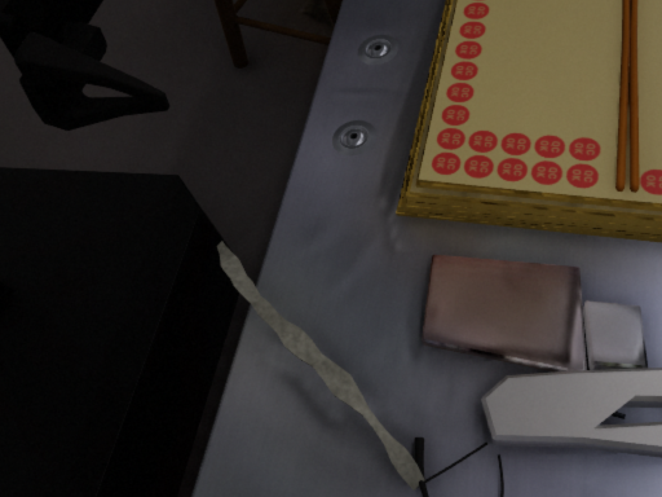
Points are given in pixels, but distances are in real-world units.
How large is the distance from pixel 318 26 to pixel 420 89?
50.31 inches

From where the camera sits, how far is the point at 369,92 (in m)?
0.35

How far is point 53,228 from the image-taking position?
106.9cm

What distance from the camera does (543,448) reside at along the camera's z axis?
0.24 meters

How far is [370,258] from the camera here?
29.7 centimetres

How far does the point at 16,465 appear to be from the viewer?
868 mm

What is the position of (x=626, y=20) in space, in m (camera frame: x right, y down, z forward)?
(0.134, -0.104, 0.294)

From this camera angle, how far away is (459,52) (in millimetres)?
310

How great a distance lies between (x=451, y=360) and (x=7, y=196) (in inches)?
41.88

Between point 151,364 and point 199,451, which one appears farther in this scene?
point 199,451

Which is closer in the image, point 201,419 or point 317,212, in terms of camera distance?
point 317,212

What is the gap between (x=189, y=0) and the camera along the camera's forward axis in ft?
5.59

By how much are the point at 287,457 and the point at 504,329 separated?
100mm

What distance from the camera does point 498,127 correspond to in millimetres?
283

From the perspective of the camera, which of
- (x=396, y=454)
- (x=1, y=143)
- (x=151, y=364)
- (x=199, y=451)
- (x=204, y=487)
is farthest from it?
(x=1, y=143)

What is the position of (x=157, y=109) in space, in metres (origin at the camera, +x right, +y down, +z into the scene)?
(-0.104, -0.083, 0.394)

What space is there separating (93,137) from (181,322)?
2.359ft
